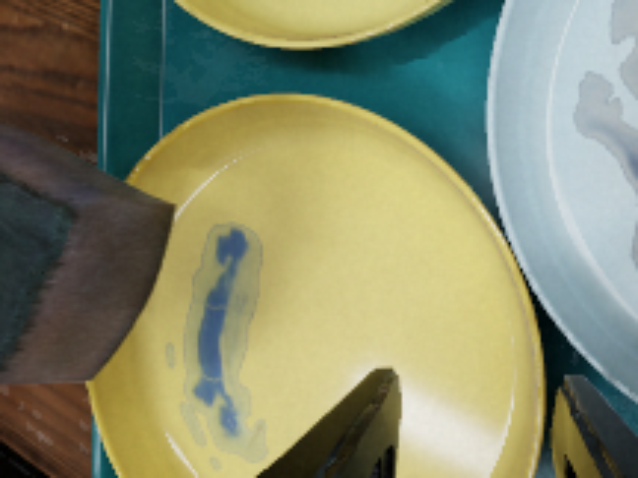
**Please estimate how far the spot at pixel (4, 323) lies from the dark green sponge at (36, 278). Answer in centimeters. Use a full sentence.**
The 3D distance between the spot at pixel (4, 323) and the dark green sponge at (36, 278) comes to 1.2 cm.

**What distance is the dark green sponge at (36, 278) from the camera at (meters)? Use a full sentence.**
The dark green sponge at (36, 278) sits 0.143 m from the camera.

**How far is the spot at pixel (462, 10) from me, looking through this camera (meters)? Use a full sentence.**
Along the camera's viewing axis, the spot at pixel (462, 10) is 0.170 m out.

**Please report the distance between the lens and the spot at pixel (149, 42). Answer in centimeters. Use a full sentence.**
The z-distance from the camera to the spot at pixel (149, 42) is 24.5 cm.

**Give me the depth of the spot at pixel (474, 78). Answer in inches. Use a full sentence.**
From the viewpoint of this photo, the spot at pixel (474, 78) is 6.6 in away.

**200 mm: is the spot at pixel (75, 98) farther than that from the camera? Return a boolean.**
true

